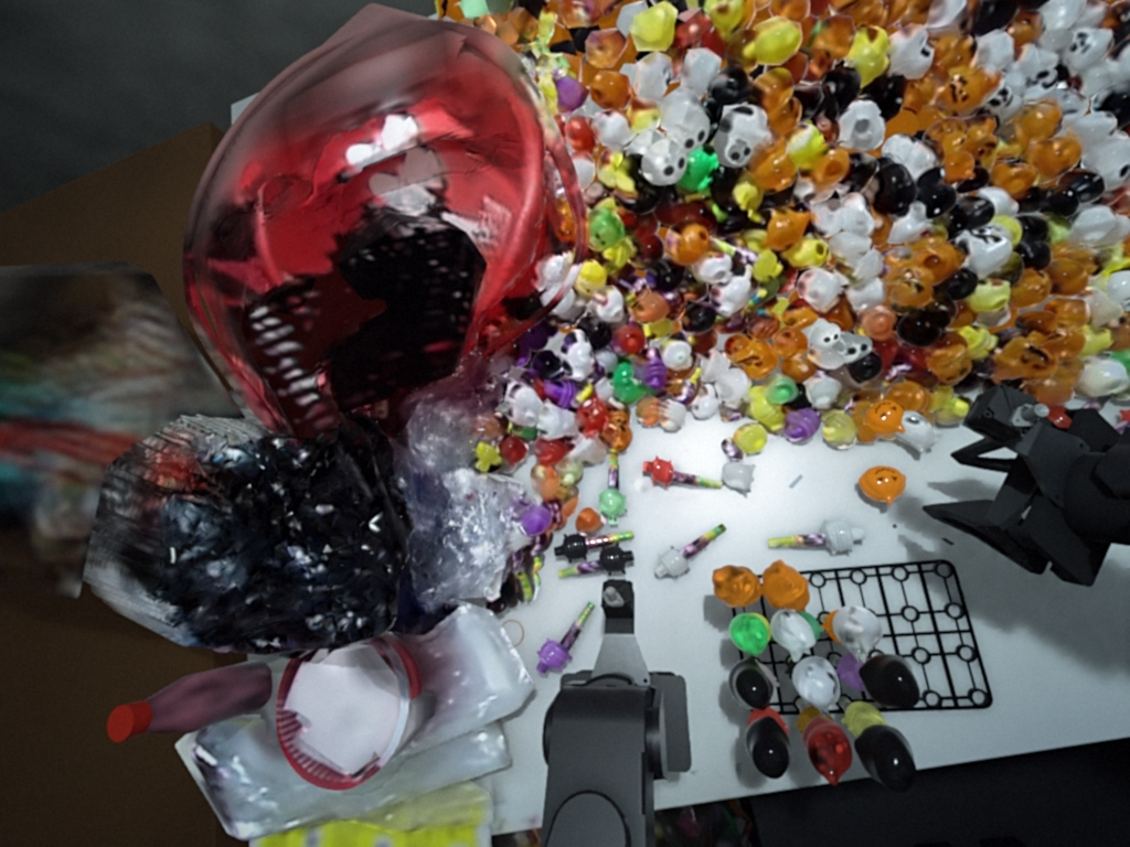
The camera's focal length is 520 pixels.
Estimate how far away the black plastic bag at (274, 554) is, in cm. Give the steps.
Physical size ≈ 20.4 cm
Edge pixels: (263, 655), (289, 434)
Apparent size = √((289 - 263)² + (655 - 434)²) = 223 px
Distance = focal length · physical size / apparent size = 520 · 20.4 / 223 = 47.6 cm
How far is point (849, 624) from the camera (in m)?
0.389
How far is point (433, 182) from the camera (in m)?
0.577
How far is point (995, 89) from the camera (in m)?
0.510
